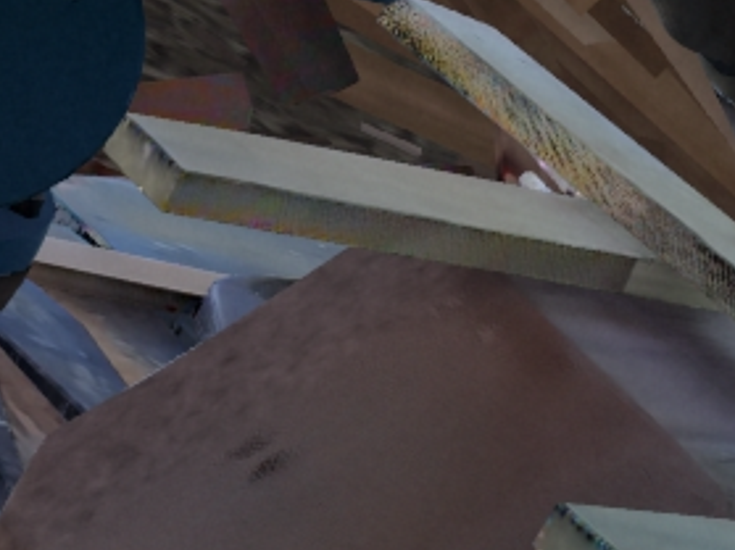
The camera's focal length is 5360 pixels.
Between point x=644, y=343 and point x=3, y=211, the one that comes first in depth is point x=3, y=211.
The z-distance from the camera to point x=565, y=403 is 1.81 m.
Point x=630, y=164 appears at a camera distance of 1.94 m.
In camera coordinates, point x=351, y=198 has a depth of 1.80 m.
